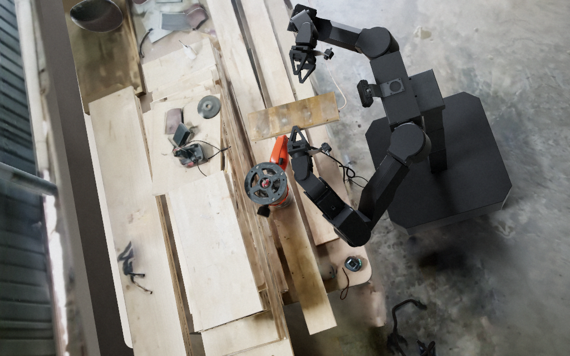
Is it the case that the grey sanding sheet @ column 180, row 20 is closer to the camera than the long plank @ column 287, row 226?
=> no
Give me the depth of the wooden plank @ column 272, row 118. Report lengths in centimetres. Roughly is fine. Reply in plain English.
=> It's about 200 cm away.
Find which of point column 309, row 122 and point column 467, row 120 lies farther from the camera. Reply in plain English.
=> Point column 467, row 120 is the farther one.
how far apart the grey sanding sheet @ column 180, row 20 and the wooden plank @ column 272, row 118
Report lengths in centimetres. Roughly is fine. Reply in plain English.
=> Somewhere around 113 cm.
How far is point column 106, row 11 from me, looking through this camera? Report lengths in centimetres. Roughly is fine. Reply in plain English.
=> 286 cm or so.
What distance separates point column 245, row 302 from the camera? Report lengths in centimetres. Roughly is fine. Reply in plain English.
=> Maybe 202 cm.
